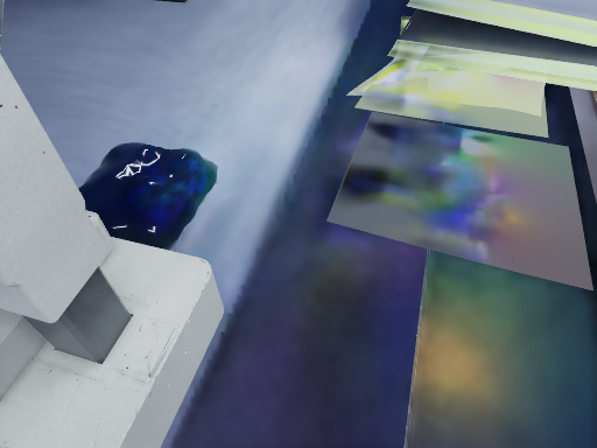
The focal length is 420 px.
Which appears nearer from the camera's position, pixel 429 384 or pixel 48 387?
pixel 429 384

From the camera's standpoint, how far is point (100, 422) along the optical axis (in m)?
0.805

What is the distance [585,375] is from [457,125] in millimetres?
456

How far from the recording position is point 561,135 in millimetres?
727

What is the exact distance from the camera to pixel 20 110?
1.863 ft

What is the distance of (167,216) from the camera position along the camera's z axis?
4.226ft

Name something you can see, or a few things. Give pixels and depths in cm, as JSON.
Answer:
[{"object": "flat rectangular sheet", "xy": [510, 215], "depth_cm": 60.4}]

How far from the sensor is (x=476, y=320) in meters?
0.500

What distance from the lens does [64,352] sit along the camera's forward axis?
35.64 inches

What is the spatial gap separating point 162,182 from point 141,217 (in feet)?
0.457

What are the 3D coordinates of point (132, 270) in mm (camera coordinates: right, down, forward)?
(-410, 114, 1043)

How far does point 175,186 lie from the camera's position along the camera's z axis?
136.8 cm

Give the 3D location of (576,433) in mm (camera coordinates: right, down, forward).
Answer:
(273, 205, 415)

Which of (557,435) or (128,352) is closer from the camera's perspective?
(557,435)

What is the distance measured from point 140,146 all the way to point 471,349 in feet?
4.404

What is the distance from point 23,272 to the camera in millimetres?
626

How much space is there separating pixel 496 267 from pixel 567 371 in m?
0.142
